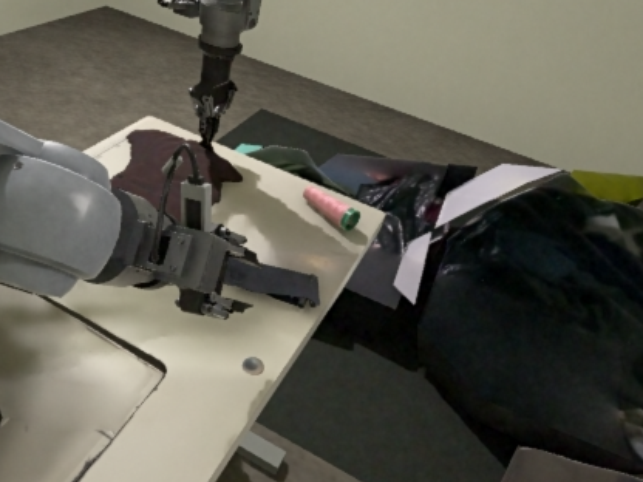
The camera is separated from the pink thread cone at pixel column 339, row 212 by 0.83 meters.
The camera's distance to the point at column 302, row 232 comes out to 0.82 meters.
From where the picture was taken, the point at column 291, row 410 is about 1.43 meters away.
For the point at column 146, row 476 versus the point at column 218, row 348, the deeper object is the point at column 218, row 348.
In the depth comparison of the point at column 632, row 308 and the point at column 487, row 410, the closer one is the point at column 487, row 410.
